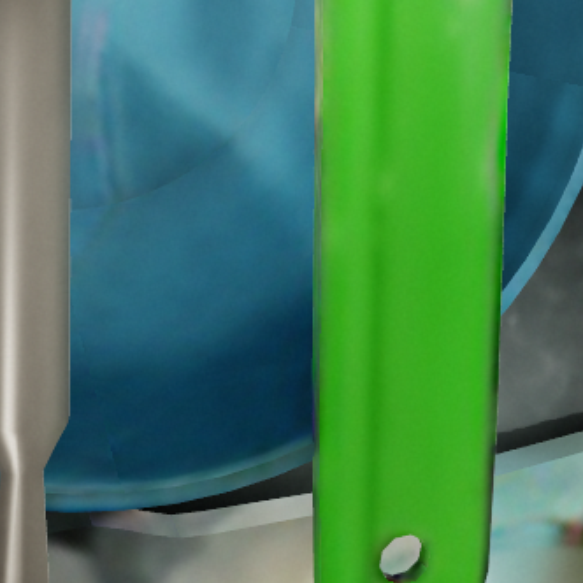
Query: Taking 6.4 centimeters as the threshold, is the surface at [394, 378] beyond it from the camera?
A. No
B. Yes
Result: B. Yes
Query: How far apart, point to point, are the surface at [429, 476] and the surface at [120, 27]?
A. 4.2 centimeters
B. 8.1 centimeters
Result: B. 8.1 centimeters
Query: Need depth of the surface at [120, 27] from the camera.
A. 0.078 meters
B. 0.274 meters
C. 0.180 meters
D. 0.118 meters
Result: C. 0.180 meters
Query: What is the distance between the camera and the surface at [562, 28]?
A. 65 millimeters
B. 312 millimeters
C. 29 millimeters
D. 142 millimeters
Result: D. 142 millimeters
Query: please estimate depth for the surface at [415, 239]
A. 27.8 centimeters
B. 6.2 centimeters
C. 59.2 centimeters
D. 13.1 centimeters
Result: D. 13.1 centimeters
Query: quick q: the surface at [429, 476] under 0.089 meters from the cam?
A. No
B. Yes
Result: A. No
